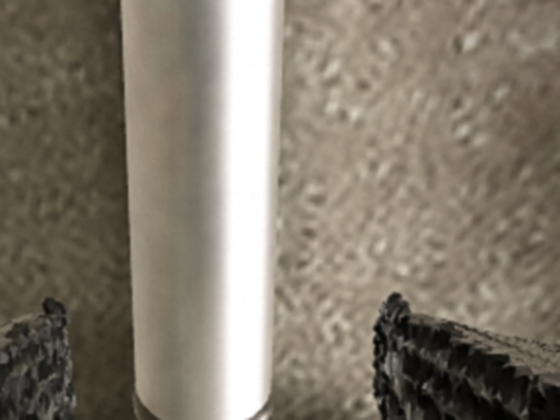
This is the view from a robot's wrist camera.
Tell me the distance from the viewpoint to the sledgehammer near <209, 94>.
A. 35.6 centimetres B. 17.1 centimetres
B. 17.1 centimetres
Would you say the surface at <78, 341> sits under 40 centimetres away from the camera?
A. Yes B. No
A. Yes
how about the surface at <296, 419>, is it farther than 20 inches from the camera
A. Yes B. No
B. No
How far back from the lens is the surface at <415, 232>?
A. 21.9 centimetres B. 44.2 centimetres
A. 21.9 centimetres
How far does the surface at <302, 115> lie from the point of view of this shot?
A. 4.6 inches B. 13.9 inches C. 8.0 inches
C. 8.0 inches
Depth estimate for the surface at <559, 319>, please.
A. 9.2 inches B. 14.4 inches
A. 9.2 inches
